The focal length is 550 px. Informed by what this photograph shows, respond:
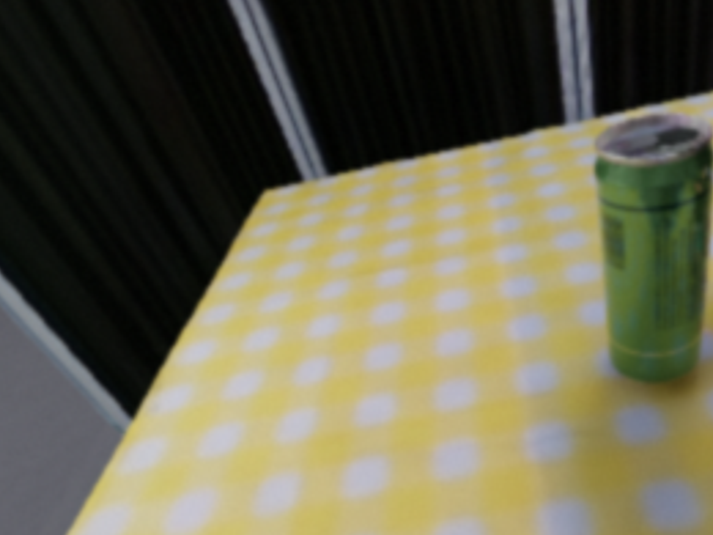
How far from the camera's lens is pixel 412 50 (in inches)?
38.77

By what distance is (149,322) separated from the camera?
907mm

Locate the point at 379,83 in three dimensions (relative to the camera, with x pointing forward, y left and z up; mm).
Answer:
(1018, -65, 303)

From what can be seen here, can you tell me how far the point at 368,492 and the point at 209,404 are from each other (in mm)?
170

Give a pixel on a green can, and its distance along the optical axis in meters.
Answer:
[656, 338], 0.269 meters

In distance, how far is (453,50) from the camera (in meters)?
0.98

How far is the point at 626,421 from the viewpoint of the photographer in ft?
0.91

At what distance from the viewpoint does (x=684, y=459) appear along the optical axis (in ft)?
0.80

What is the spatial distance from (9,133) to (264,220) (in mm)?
300

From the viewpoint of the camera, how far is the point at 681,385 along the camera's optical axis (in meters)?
0.28

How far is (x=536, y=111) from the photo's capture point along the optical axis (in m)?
1.00

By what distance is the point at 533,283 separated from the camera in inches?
16.73

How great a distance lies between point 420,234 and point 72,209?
491mm

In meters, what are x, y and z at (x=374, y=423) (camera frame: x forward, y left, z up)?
(0.354, -0.017, -0.105)

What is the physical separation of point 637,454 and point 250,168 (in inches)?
33.44
